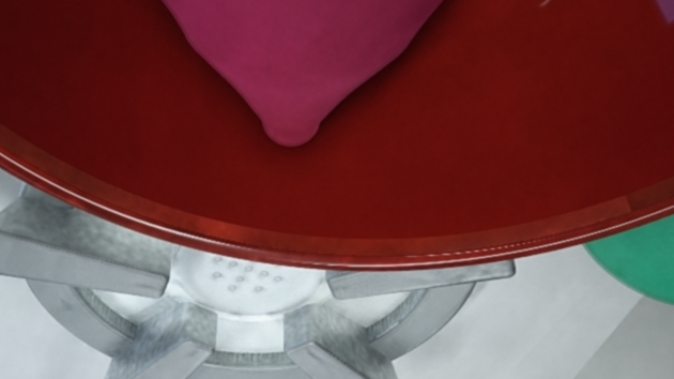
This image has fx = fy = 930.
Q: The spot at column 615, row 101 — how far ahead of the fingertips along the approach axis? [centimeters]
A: 6
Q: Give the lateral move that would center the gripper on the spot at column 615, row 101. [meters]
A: 0.06 right
